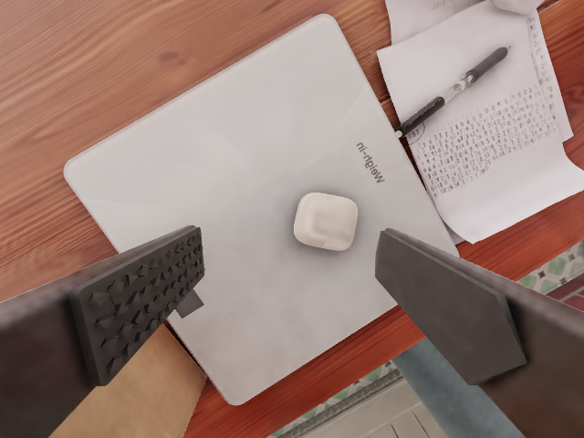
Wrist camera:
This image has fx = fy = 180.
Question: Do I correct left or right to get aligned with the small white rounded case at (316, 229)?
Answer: right

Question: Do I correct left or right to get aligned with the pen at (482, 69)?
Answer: right

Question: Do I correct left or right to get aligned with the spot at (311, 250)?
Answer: right

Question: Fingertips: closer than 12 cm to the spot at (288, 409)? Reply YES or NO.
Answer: NO

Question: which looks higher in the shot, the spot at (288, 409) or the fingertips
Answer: the fingertips

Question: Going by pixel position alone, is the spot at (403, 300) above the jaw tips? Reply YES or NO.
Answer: NO

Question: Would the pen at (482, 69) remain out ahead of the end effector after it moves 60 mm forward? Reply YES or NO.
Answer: YES

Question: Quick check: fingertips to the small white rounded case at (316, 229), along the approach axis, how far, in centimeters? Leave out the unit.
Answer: 5.0

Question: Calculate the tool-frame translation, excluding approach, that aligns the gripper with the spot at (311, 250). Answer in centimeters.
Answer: right: 1.9 and down: 2.9

